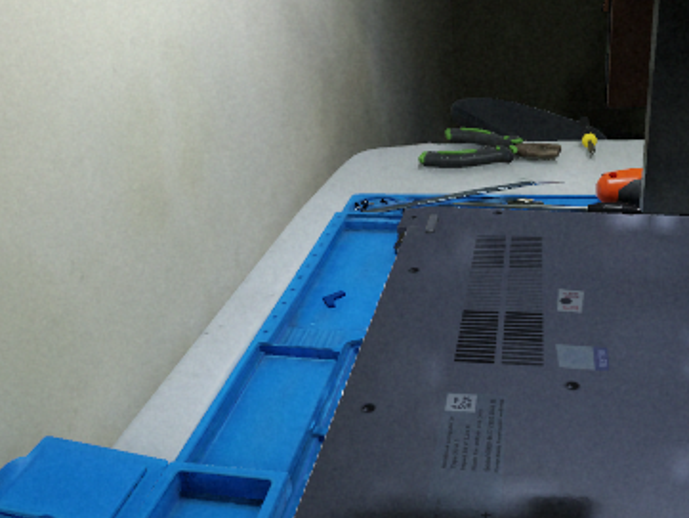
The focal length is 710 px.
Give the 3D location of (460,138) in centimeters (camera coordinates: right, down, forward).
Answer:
(11.1, -11.4, 66.6)

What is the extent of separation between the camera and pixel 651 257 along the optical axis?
1.288 feet

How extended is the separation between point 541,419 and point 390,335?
0.090 m

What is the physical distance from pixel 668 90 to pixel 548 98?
1.974 meters

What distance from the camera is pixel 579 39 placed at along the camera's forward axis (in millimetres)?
1903

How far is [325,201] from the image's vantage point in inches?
22.67

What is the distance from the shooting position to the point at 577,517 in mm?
240

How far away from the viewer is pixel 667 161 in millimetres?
144

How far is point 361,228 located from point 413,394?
223 millimetres

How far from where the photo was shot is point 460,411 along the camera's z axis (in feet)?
0.965

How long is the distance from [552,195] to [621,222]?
3.91 inches

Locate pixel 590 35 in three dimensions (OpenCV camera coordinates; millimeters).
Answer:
(673, -610, 1892)

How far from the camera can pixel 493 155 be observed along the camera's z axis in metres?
0.609

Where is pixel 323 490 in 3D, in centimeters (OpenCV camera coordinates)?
(-0.7, 8.4, 26.5)

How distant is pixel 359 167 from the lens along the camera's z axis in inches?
25.31

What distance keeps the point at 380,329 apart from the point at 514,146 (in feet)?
1.050

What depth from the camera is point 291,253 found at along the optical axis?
49.6 cm
